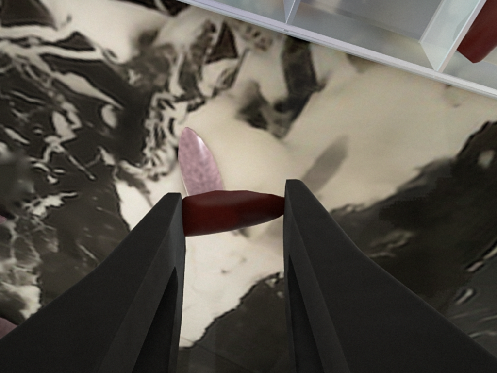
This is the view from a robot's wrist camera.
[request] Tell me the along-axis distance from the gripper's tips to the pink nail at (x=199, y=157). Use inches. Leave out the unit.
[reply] 1.3
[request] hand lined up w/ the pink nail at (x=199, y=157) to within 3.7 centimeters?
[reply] yes
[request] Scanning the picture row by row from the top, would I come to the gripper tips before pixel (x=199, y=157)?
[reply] no
